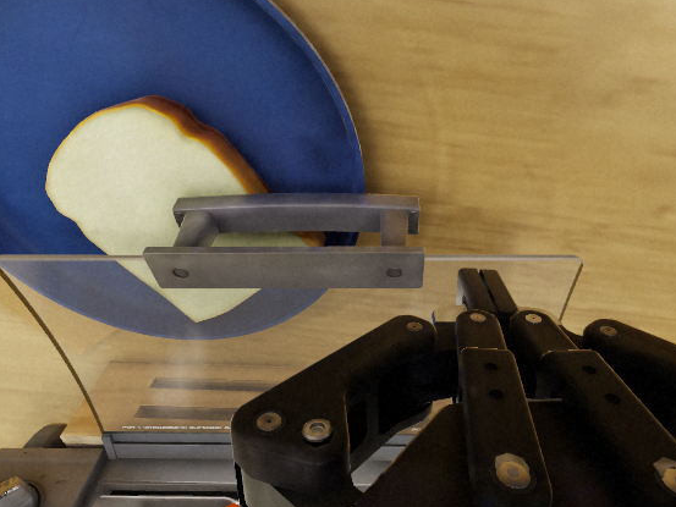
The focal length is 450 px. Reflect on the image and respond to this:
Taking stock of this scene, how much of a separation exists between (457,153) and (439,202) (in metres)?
0.033

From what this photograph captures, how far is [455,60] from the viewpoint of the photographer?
218 mm

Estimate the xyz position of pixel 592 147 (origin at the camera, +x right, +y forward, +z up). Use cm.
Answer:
(14.2, 23.5, 5.9)

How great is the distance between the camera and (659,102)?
217mm

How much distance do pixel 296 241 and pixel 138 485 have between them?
19.7cm

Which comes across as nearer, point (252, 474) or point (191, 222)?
point (252, 474)

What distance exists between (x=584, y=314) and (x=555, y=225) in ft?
0.275

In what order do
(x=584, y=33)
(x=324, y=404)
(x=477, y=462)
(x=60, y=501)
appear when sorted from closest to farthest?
(x=477, y=462) < (x=324, y=404) < (x=584, y=33) < (x=60, y=501)

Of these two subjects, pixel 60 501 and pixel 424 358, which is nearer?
pixel 424 358

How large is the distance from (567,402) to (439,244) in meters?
0.200

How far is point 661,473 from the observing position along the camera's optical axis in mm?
66

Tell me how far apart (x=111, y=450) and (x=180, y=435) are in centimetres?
4.9

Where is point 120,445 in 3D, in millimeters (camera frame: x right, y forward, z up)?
(-145, 324, -129)

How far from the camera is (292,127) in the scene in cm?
24.6

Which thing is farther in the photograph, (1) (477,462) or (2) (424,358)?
(2) (424,358)

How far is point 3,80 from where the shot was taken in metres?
0.249

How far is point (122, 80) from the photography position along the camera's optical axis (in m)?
0.241

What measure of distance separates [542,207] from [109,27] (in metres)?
0.251

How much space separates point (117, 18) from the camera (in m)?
0.223

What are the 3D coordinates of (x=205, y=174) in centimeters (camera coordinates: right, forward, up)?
(-6.9, 24.5, 4.3)

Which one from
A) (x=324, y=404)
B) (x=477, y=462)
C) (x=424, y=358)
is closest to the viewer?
(x=477, y=462)

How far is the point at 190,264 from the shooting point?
0.219 meters

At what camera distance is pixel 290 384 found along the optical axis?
99mm
